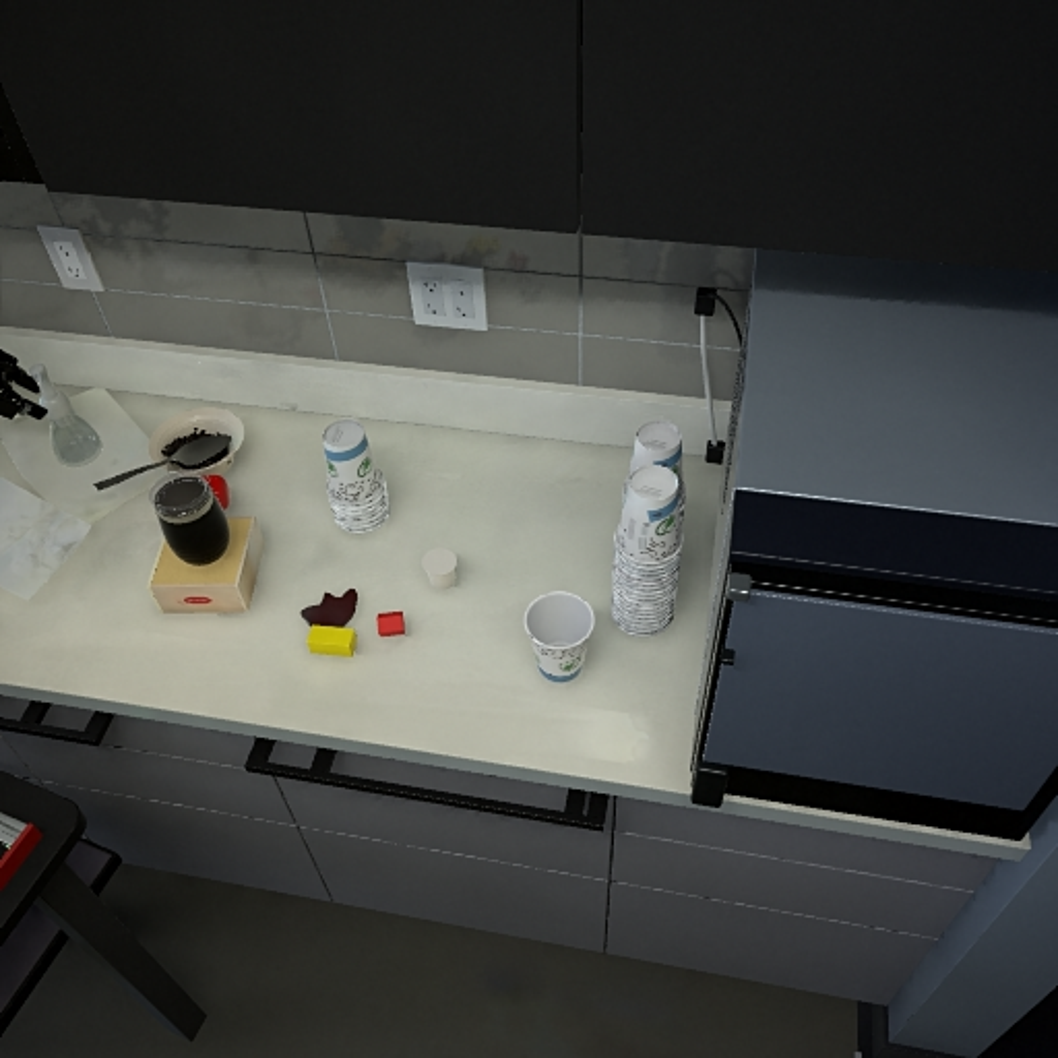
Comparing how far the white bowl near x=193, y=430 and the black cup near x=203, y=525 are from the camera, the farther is the white bowl.
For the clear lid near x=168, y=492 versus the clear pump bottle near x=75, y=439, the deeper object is the clear pump bottle.
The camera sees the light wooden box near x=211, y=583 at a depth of 1.42 m.
